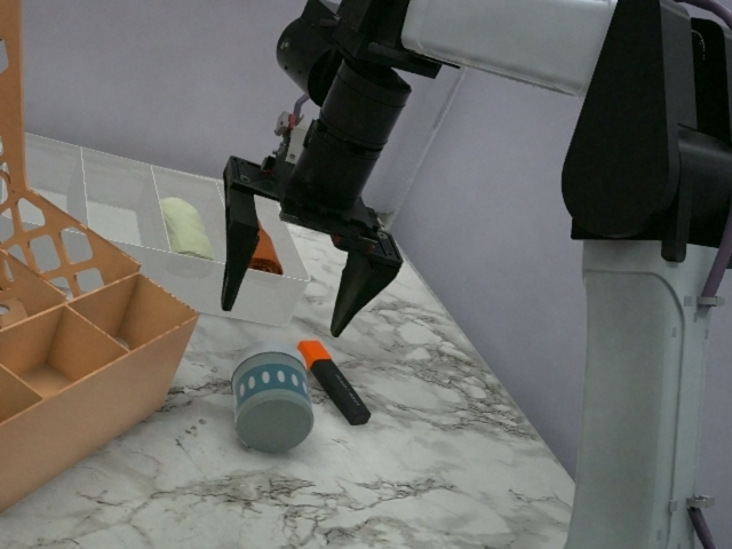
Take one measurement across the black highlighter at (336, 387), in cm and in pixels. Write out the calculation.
Actual size ~ 7.7 cm
Edges: (316, 360), (364, 424)
Apparent size = sqrt((364 - 316)**2 + (424 - 360)**2) = 80 px
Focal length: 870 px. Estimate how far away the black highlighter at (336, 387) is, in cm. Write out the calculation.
Distance from the camera = focal length * actual size / apparent size = 870 * 7.7 / 80 = 83.7 cm
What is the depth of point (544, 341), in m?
0.963
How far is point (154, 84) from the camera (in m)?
0.991
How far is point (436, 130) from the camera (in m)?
1.162
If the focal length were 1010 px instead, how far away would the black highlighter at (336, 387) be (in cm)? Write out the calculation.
Distance from the camera = focal length * actual size / apparent size = 1010 * 7.7 / 80 = 97.2 cm
